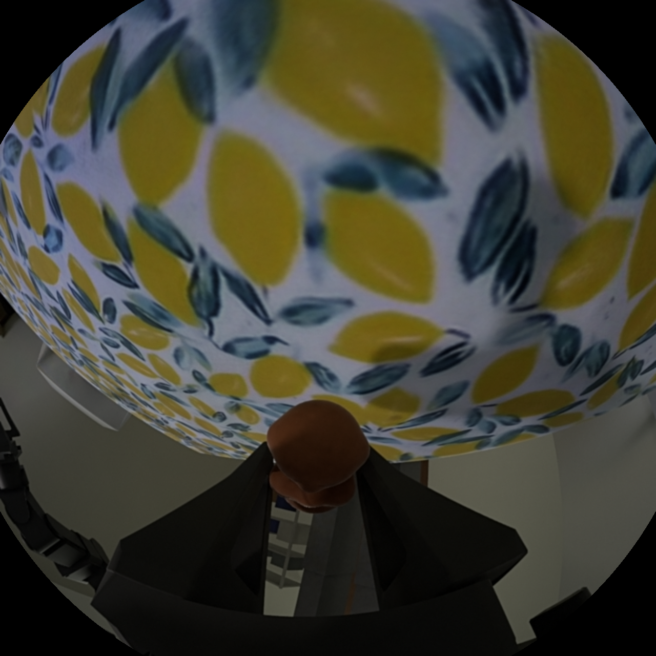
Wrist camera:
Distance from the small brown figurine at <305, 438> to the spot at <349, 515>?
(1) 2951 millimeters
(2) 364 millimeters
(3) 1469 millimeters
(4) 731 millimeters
2
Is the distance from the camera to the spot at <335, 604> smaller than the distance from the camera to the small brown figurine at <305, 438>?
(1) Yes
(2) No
2
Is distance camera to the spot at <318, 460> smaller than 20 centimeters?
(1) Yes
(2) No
1
